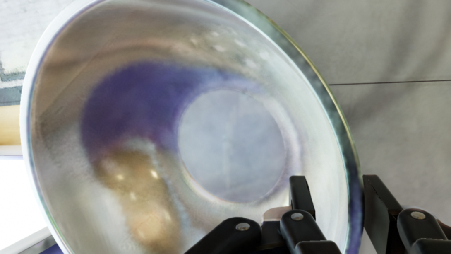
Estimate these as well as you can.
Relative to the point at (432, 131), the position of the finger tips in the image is lower.
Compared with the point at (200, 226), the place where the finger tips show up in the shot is higher.
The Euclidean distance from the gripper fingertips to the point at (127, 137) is 15.7 centimetres.
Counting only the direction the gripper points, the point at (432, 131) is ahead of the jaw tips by 4.2 centimetres.
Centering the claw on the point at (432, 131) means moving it 6.1 centimetres to the right and 2.0 centimetres up.
